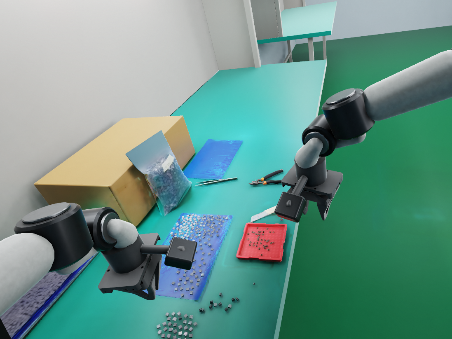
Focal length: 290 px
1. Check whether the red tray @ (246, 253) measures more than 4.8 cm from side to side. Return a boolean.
true
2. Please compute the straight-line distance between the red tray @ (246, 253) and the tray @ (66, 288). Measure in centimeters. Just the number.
40.2
